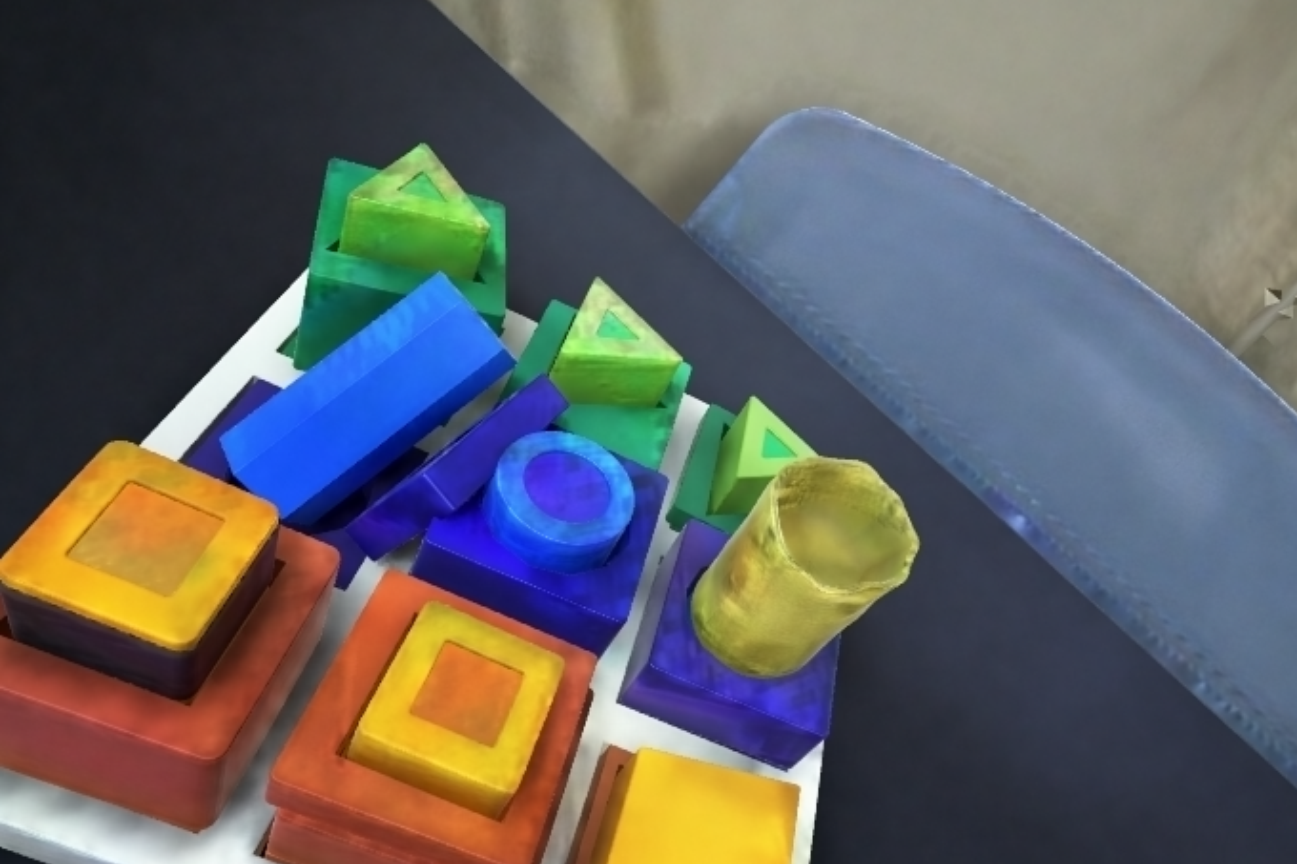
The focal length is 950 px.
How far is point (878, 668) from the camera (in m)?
0.341
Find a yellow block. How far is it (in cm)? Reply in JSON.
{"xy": [456, 716], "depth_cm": 20.0}
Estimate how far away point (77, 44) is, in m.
0.365
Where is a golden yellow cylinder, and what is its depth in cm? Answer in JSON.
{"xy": [790, 544], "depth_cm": 25.8}
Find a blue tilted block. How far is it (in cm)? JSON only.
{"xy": [432, 370], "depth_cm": 25.5}
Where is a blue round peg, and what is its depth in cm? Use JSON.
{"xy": [571, 502], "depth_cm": 24.9}
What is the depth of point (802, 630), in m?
0.247
